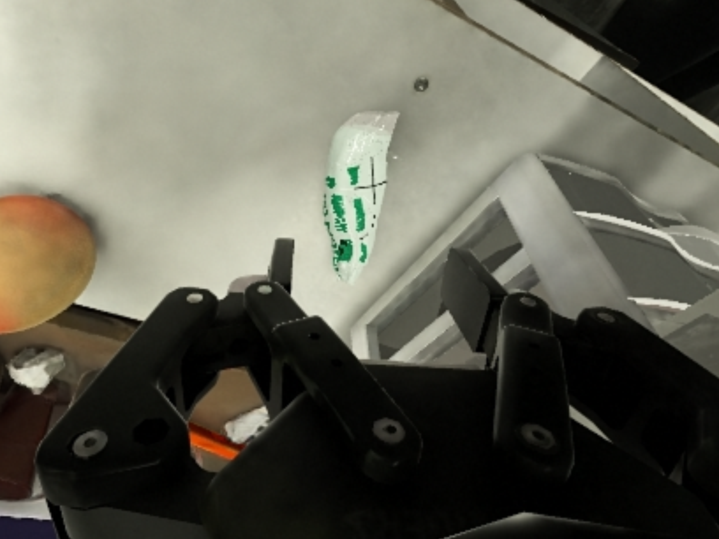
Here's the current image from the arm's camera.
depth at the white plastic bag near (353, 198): 23.9 centimetres
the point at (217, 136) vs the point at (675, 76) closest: the point at (217, 136)
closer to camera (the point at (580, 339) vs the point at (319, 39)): the point at (580, 339)
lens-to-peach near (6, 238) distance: 20.4 centimetres
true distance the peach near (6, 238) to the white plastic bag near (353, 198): 18.7 centimetres
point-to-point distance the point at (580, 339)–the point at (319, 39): 16.5 centimetres
